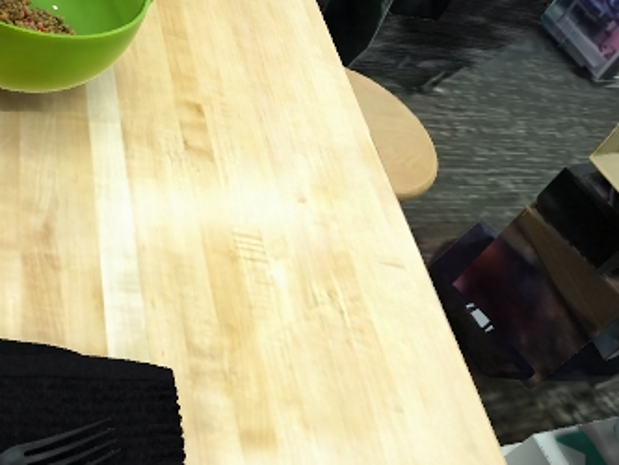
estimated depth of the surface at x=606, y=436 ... 183.8 cm
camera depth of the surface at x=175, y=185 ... 61.5 cm
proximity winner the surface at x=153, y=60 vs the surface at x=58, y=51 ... the surface at x=58, y=51
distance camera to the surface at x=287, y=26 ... 86.0 cm
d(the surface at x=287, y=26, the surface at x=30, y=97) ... 34.1 cm
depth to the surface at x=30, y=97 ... 60.2 cm
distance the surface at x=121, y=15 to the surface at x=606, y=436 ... 156.9 cm
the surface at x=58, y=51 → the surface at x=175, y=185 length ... 13.9 cm
